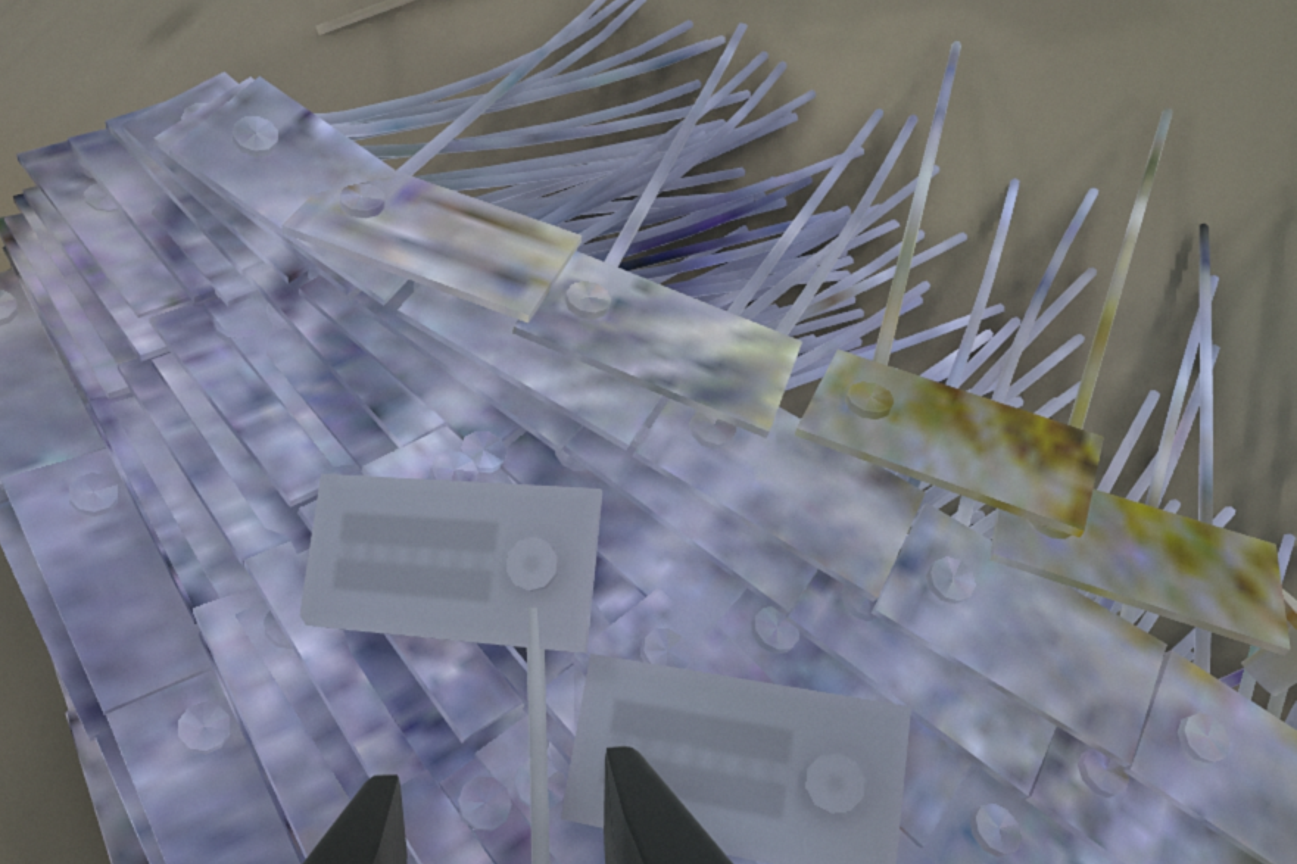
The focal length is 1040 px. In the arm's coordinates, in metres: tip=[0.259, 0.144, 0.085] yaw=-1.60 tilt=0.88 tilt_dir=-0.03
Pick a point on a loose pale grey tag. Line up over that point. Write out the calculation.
Loose pale grey tag: at (471, 549)
Going straight down, the gripper lands at: (506, 824)
Error right in the image ≈ -0.004 m
Error up in the image ≈ 0.033 m
Image right, in the arm's axes = (cos(yaw), sin(yaw)) = (cos(-1.60), sin(-1.60)) = (-0.029, -1.000)
Image up, in the arm's axes = (-sin(yaw), cos(yaw)) = (1.000, -0.029)
Move = error right * image right + error up * image up = -0.004 * (-0.029, -1.000) + 0.033 * (1.000, -0.029) = (0.033, 0.003) m
Goal = tip + move = (0.259, 0.144) + (0.033, 0.003) = (0.292, 0.147) m
Length of the move = sqrt(0.033^2 + 0.003^2) = 0.033 m
Already lined up (within 0.02 m)? 0.033 >= 0.02, so no
